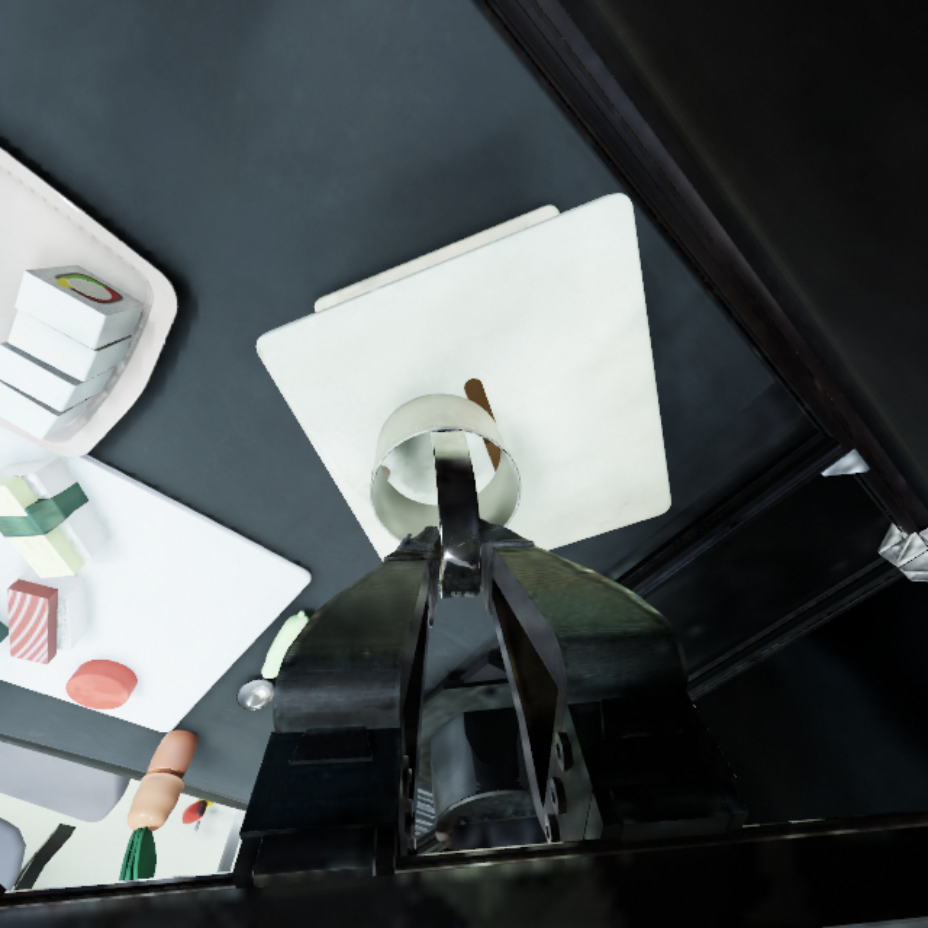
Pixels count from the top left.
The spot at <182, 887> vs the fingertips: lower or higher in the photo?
lower

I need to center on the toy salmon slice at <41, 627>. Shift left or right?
left

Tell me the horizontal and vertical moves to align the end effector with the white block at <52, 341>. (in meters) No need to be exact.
0.20 metres left, then 0.04 metres up

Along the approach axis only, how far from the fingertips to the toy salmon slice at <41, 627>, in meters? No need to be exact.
approximately 0.13 metres

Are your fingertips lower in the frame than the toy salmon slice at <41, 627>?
no

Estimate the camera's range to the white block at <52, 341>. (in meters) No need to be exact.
approximately 0.23 metres

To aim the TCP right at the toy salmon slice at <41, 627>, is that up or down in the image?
down

